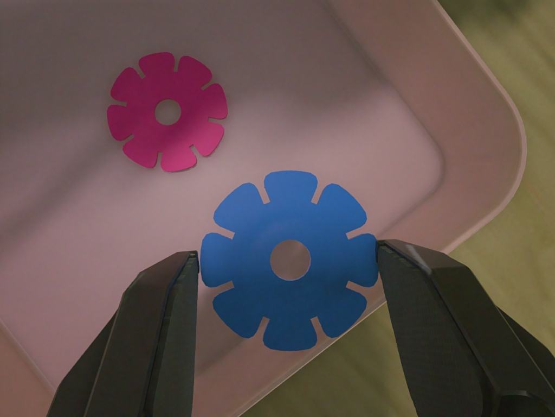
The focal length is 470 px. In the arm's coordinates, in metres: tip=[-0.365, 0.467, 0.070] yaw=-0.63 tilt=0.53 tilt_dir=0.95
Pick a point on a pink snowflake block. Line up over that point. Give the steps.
Pink snowflake block: at (168, 84)
Where the gripper would land: (279, 243)
Offset right in the picture ≈ -0.038 m
Offset up in the picture ≈ 0.057 m
Picture right, in the arm's axes = (cos(yaw), sin(yaw)) = (cos(-0.63), sin(-0.63)) = (0.808, -0.589)
Picture up, in the arm's axes = (-sin(yaw), cos(yaw)) = (0.589, 0.808)
Move = offset right × picture right + offset up × picture up = -0.038 × (0.808, -0.589) + 0.057 × (0.589, 0.808) = (0.003, 0.068) m
New position = tip + move = (-0.365, 0.467) + (0.003, 0.068) = (-0.362, 0.535) m
Distance to move = √(0.003² + 0.068²) = 0.068 m
Lined up before the move (within 0.02 m)? 0.068 ≥ 0.02, so no
